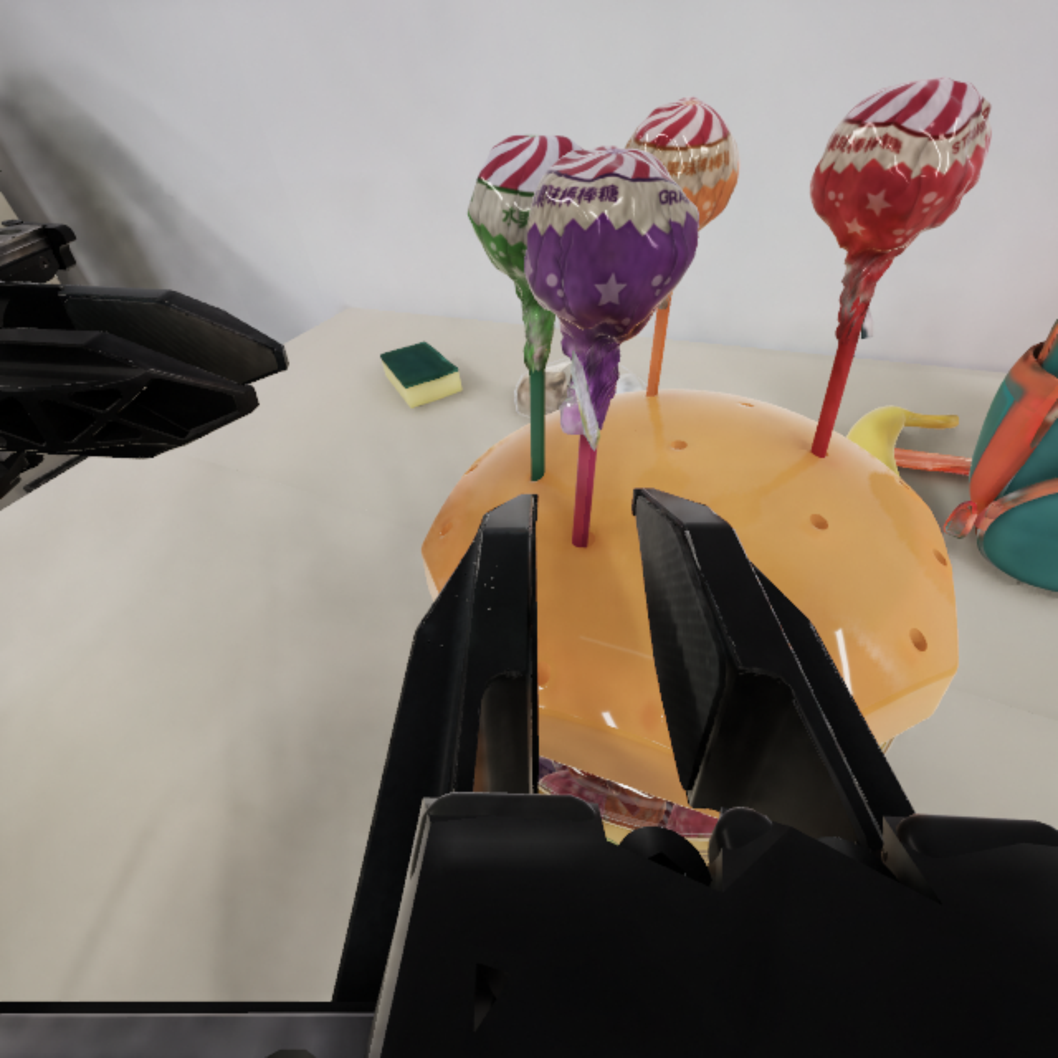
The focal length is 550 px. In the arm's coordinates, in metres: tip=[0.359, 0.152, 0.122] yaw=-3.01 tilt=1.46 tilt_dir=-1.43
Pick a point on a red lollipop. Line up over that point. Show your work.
Red lollipop: pixel (936, 154)
Where the gripper would land: (590, 593)
Offset right in the picture ≈ 0.064 m
Offset up in the picture ≈ 0.031 m
Picture right, in the arm's axes = (cos(yaw), sin(yaw)) = (cos(-3.01), sin(-3.01)) = (-0.991, -0.131)
Picture up, in the arm's axes = (-sin(yaw), cos(yaw)) = (0.131, -0.991)
Move = offset right × picture right + offset up × picture up = 0.064 × (-0.991, -0.131) + 0.031 × (0.131, -0.991) = (-0.059, -0.039) m
Goal = tip + move = (0.359, 0.152) + (-0.059, -0.039) = (0.300, 0.113) m
Distance to move = √((-0.059)² + (-0.039)²) = 0.071 m
Lined up before the move (within 0.02 m)? 0.071 ≥ 0.02, so no
